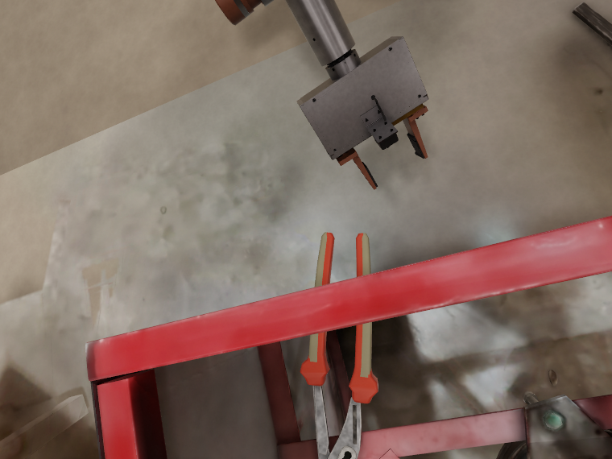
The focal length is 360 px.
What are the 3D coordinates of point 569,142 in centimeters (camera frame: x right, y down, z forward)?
(51.7, -17.1, 69.5)

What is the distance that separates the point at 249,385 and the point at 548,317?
22.95 inches

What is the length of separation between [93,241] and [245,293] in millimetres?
487

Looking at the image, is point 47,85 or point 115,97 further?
point 47,85

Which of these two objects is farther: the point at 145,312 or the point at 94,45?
the point at 94,45

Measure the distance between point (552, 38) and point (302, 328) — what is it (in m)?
0.869

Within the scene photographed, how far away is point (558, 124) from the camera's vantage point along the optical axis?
0.705 metres

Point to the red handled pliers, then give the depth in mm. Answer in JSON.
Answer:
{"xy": [312, 366], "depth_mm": 390}

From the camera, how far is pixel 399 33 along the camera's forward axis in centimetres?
82.6

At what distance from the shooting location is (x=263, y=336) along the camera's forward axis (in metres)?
0.190

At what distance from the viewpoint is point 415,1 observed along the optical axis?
825 mm

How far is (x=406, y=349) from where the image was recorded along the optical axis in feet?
2.382

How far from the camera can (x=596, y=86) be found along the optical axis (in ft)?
2.282

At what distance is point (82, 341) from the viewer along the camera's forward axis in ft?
3.130

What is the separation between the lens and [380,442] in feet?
1.252

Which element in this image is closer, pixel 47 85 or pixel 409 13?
pixel 409 13

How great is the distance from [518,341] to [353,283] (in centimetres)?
64.6

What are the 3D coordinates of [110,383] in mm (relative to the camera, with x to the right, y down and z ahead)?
(-116, 91, 212)
